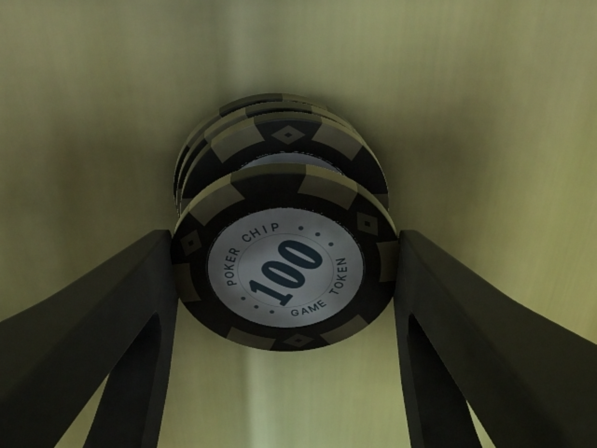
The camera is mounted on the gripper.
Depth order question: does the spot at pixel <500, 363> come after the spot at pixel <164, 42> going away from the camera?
no
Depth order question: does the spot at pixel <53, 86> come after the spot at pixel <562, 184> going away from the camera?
no
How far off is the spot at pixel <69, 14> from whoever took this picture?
Approximately 100 mm.
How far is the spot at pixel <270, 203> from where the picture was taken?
I'd say 95 mm.
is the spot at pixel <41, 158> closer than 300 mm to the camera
yes
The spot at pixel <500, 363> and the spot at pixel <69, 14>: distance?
I'd say 87 mm.
